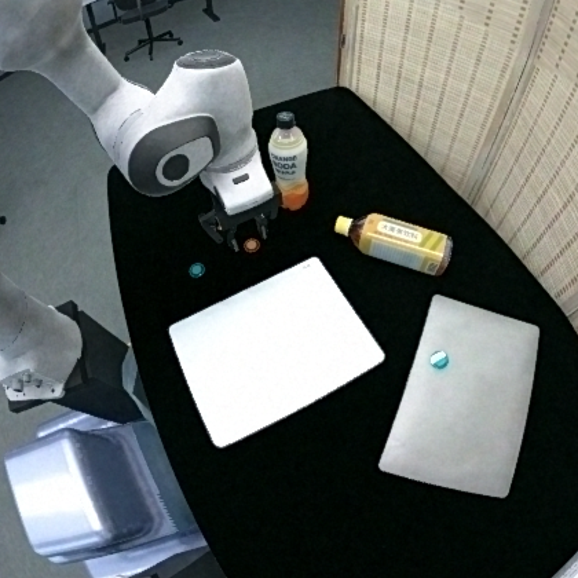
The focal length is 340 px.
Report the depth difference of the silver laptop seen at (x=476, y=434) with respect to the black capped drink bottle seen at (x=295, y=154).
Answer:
-10 centimetres
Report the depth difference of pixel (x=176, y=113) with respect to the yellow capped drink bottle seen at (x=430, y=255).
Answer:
-22 centimetres
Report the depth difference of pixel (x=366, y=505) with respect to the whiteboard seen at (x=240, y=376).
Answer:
-10 centimetres
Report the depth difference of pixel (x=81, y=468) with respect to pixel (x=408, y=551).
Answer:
7 centimetres
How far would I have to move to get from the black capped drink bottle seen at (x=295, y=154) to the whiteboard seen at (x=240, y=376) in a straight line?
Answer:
36 centimetres
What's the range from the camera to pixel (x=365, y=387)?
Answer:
50 centimetres
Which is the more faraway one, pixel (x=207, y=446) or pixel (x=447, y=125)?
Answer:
Pixel (x=447, y=125)
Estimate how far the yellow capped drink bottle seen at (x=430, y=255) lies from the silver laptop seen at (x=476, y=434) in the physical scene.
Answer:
30 centimetres
